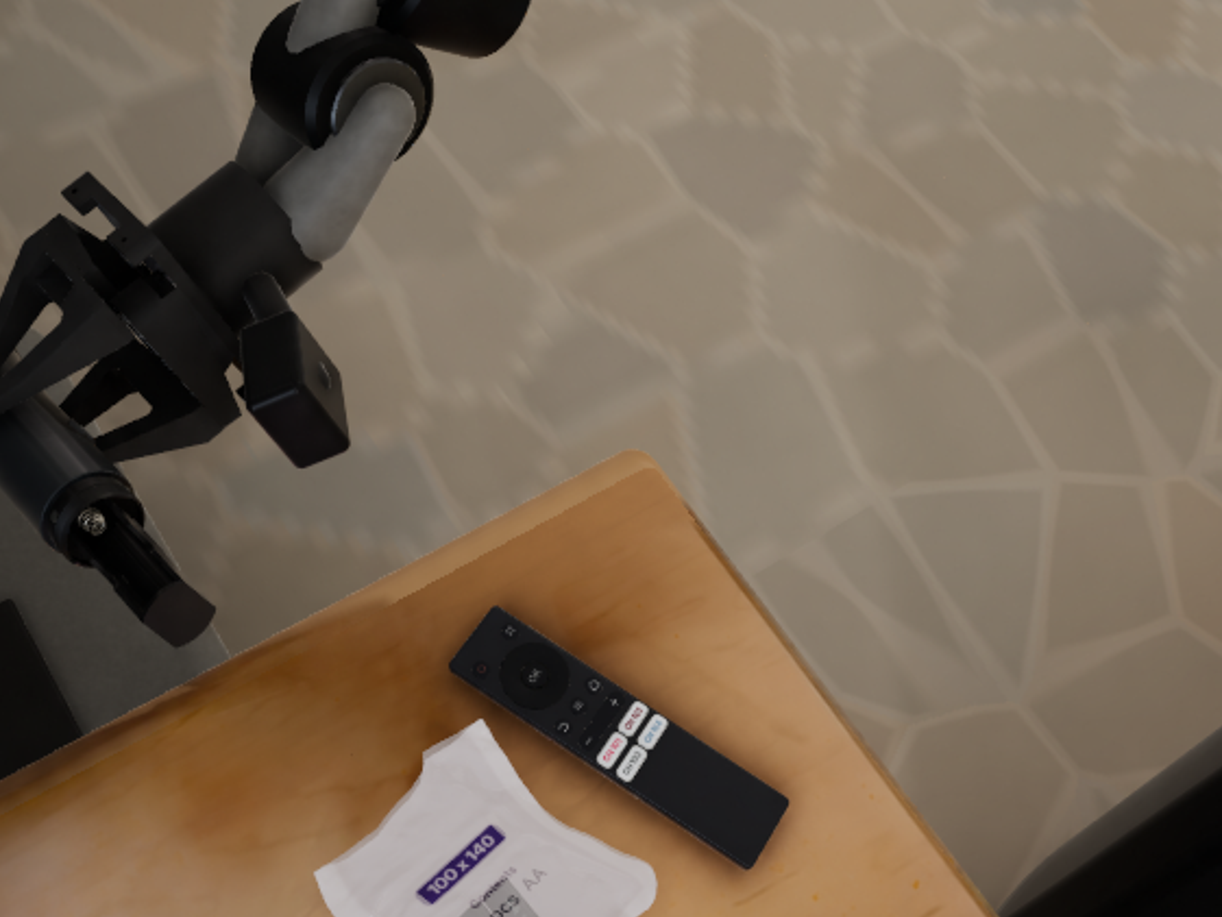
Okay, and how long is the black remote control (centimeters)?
17.2 centimetres

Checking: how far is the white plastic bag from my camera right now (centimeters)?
69.0 centimetres

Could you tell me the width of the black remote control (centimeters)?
4.1 centimetres

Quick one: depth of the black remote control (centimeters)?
74.8 centimetres

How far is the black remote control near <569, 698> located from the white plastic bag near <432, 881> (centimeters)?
10.7 centimetres

